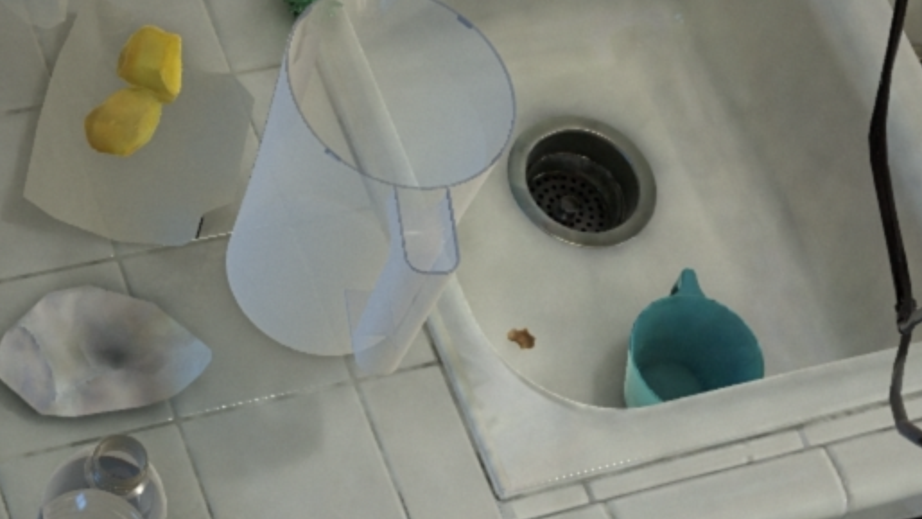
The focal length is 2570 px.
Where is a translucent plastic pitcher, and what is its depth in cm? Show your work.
Pixel: (382, 96)
Edges: (291, 348), (436, 0)
Size in the image = sqrt((436 - 291)**2 + (348 - 0)**2) = 377 px
Physical size ~ 22.8 cm
Depth = focal length * physical size / size in the image = 2570 * 22.8 / 377 = 155.4 cm
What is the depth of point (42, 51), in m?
1.585
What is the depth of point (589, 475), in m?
1.541
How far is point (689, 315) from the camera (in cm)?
180.5
